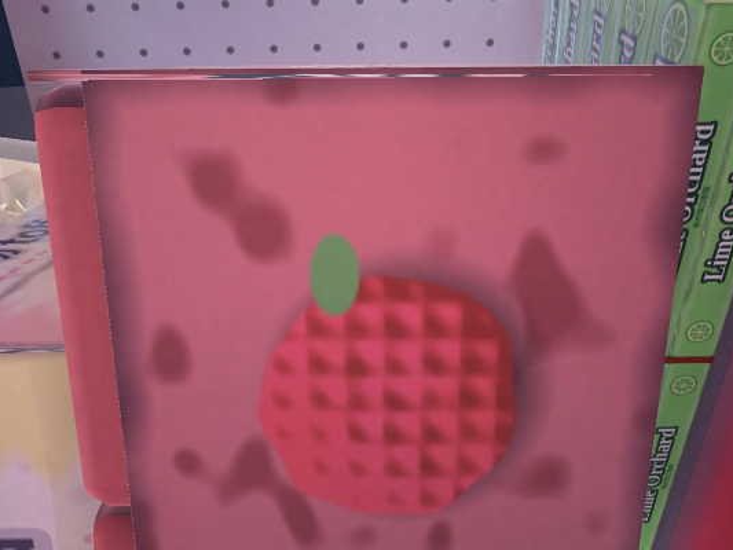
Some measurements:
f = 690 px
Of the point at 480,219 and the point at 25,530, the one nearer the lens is the point at 480,219.
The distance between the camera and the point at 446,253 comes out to 4.2 centimetres.
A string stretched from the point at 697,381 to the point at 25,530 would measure 14.2 centimetres.
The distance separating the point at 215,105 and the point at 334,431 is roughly 2.2 centimetres.
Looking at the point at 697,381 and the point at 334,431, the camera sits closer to the point at 334,431.
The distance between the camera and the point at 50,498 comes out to 6.9 centimetres.
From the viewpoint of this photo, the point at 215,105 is 3.9 centimetres away.
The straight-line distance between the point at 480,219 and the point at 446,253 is 0.3 centimetres.
